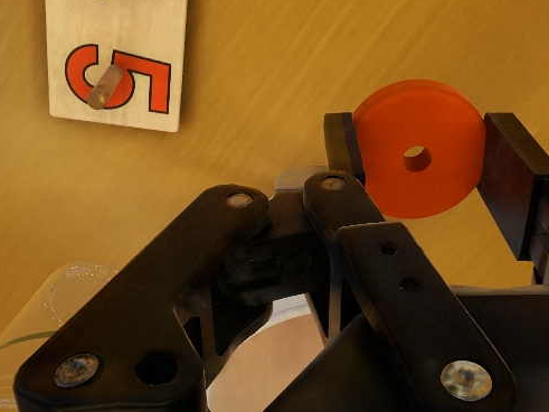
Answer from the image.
Need depth of the surface at (415, 335) from the camera. Answer in mm. Answer in JSON. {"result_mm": 82}
which one is more distant the wooden number puzzle at (88, 21) or the surface at (66, 250)
Answer in JSON. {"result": "surface at (66, 250)"}
Of the surface at (263, 122) and the surface at (131, 301), which has the smaller depth? Answer in JSON. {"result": "surface at (131, 301)"}
Let me check the distance from the surface at (272, 34) to the wooden number puzzle at (88, 21). Answer in mm. Answer in JSON. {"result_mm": 71}
